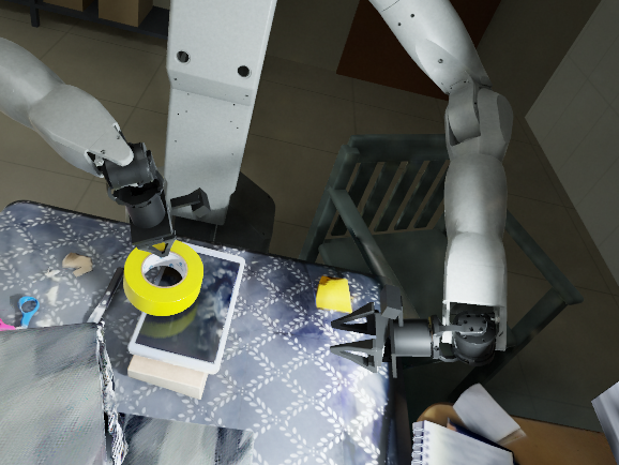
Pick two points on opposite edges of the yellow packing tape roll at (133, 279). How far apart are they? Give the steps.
Physical size ≈ 13.9 cm
Opposite edges: (123, 287), (203, 272)
Apparent size = √((203 − 123)² + (287 − 272)²) = 81 px
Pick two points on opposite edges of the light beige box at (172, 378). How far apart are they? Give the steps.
Physical size ≈ 12.8 cm
Opposite edges: (128, 367), (204, 386)
Apparent size = √((204 − 128)² + (386 − 367)²) = 78 px
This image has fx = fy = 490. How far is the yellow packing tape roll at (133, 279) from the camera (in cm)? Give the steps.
Depth = focal length × physical size ÷ apparent size = 490 × 13.9 ÷ 81 = 84.1 cm
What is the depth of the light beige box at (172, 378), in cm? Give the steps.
Depth = focal length × physical size ÷ apparent size = 490 × 12.8 ÷ 78 = 80.4 cm
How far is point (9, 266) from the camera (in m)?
0.915
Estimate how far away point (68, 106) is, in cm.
73.3
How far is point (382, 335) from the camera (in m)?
0.756
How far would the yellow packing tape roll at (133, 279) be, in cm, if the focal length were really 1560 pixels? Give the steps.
Depth = focal length × physical size ÷ apparent size = 1560 × 13.9 ÷ 81 = 267.7 cm
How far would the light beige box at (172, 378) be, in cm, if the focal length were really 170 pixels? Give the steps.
Depth = focal length × physical size ÷ apparent size = 170 × 12.8 ÷ 78 = 27.9 cm
